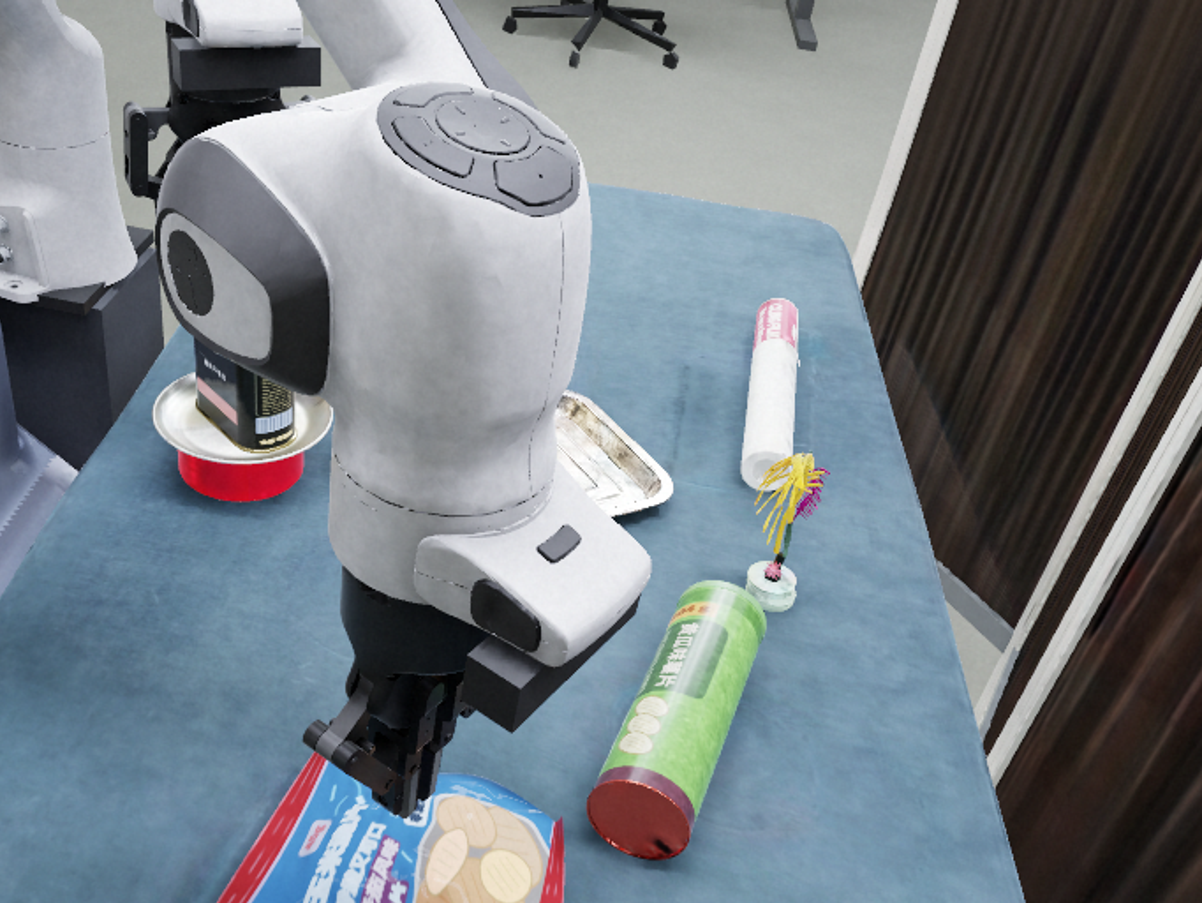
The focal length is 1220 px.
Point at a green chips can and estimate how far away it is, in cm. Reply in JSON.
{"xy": [654, 771], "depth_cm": 73.1}
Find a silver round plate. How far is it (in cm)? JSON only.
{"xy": [192, 436], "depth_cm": 96.8}
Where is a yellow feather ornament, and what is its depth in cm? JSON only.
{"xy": [764, 575], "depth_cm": 96.4}
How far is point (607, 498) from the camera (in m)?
1.046
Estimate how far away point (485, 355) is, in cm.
40.4
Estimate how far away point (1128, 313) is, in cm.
151.4
